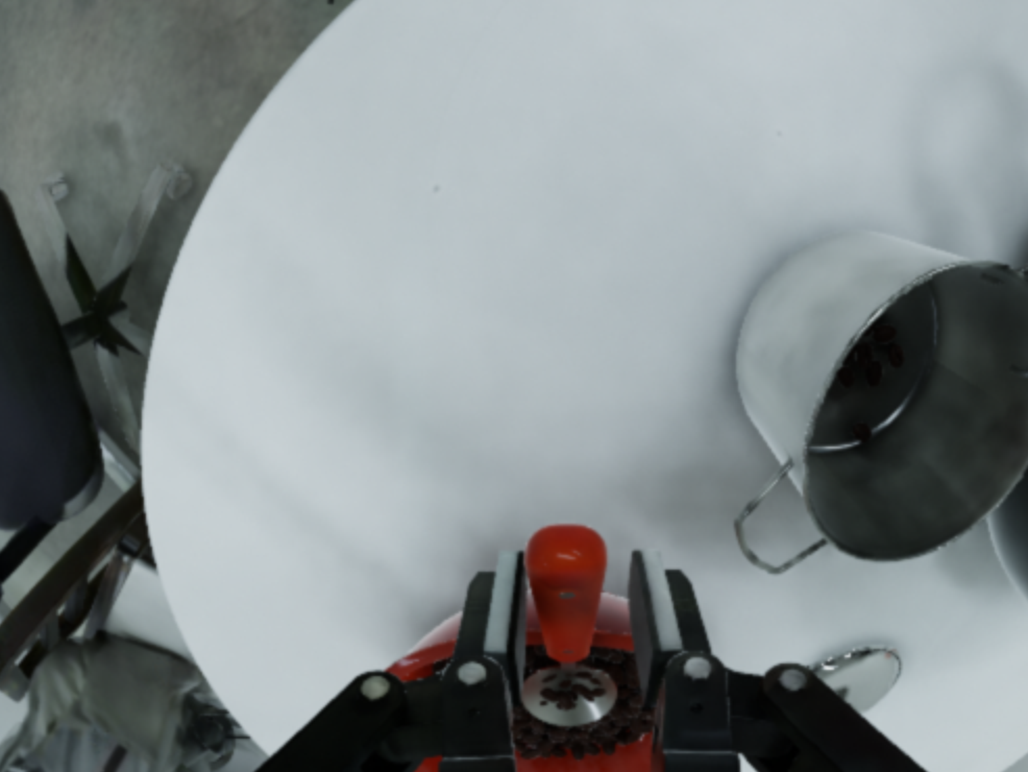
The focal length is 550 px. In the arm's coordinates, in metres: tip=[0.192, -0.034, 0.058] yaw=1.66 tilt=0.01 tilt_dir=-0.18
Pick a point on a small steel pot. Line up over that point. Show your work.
Small steel pot: pixel (947, 464)
Going straight down, the gripper lands at: (574, 451)
Error right in the picture ≈ 0.132 m
Error up in the picture ≈ 0.009 m (measured parallel to the ground, though from here the point appears below the landing spot)
Picture right, in the arm's axes = (cos(yaw), sin(yaw)) = (cos(1.66), sin(1.66)) = (-0.089, 0.996)
Picture up, in the arm's axes = (-sin(yaw), cos(yaw)) = (-0.996, -0.089)
Move = error right · picture right + error up · picture up = 0.132 · (-0.089, 0.996) + 0.009 · (-0.996, -0.089) = (-0.021, 0.131) m
Target = tip + move = (0.192, -0.034) + (-0.021, 0.131) = (0.171, 0.097) m
Distance to move = √((-0.021)² + 0.131²) = 0.133 m
Already lined up (within 0.02 m)? 0.133 ≥ 0.02, so no
